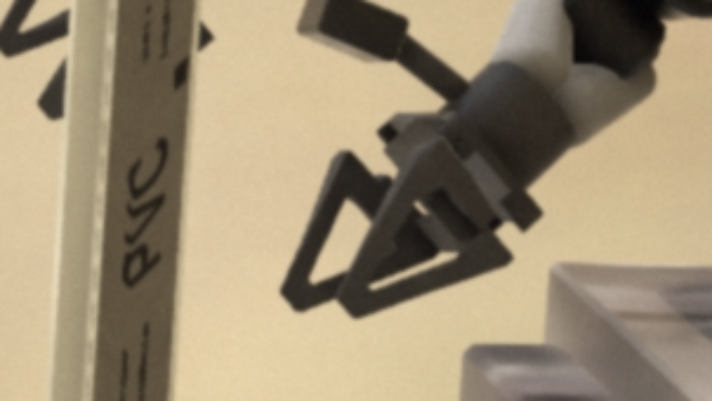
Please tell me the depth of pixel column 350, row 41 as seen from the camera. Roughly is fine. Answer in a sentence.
It's 2.4 metres away.
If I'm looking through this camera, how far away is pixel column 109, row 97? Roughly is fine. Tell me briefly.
Roughly 2.2 metres from the viewpoint.
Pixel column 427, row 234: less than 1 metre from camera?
no
